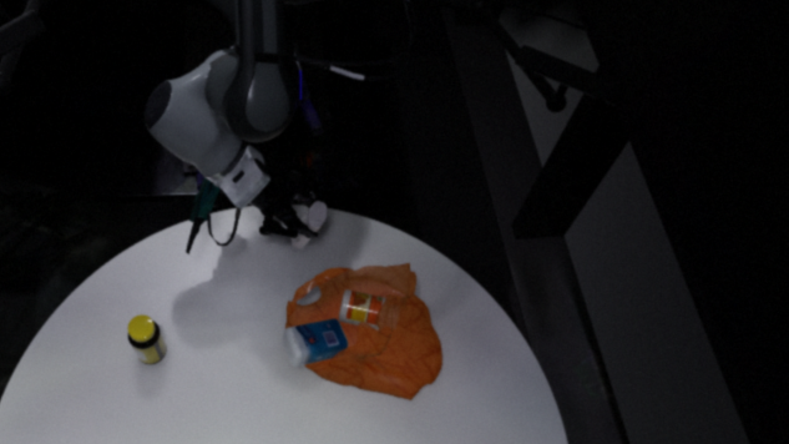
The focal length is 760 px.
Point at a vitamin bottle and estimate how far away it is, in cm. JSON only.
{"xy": [148, 349], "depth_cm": 118.6}
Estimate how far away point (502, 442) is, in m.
1.190
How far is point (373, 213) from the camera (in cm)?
262.6
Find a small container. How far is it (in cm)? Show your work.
Position in the image: (299, 349)
Endpoints: (284, 348), (345, 334)
Apparent size = sqrt((345 - 284)^2 + (348 - 334)^2) = 63 px
Physical size: about 10.0 cm
Distance from the camera = focal length * physical size / apparent size = 760 * 10.0 / 63 = 120.6 cm
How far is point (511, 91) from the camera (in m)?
2.932
